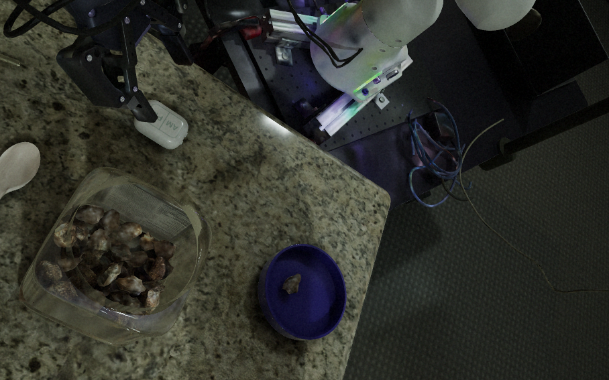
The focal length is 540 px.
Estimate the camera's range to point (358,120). 44.3in
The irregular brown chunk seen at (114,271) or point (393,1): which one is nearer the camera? the irregular brown chunk seen at (114,271)
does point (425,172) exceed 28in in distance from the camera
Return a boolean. true
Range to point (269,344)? 24.8in
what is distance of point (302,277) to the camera 26.8in
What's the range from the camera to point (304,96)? 42.0in
